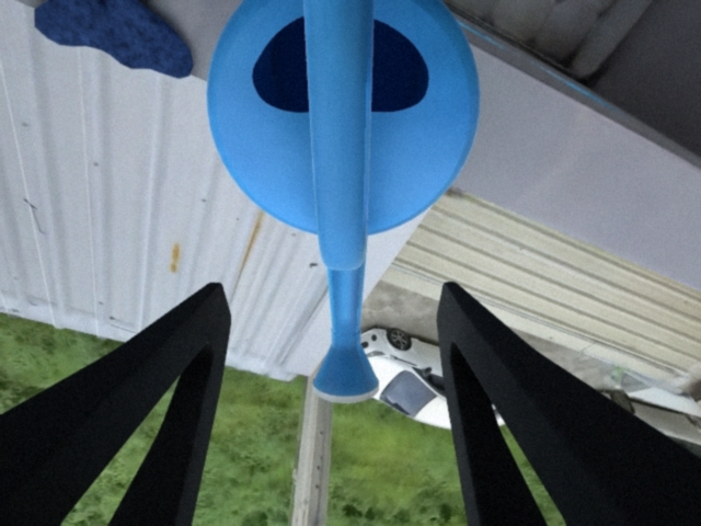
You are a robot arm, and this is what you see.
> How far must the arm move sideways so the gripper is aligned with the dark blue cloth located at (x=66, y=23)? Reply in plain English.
Relative to the jaws, the side-to-side position of the dark blue cloth is 18.8 centimeters left.
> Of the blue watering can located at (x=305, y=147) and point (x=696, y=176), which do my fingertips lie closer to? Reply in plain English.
Between the blue watering can and point (x=696, y=176), the closer to the fingers is the blue watering can.
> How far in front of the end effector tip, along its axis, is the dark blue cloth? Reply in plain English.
Measured along the approach axis, the fingertips are short of the dark blue cloth by 23.2 centimeters.
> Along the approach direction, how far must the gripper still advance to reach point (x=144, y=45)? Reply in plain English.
The forward offset of point (x=144, y=45) from the gripper's fingertips along the approach axis is 23.4 centimeters.
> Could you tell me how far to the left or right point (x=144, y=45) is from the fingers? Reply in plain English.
The left/right gap between the gripper fingers and point (x=144, y=45) measures 14.1 centimeters left.
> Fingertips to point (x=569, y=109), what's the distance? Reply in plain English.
Point (x=569, y=109) sits 29.9 centimeters from the gripper's fingertips.
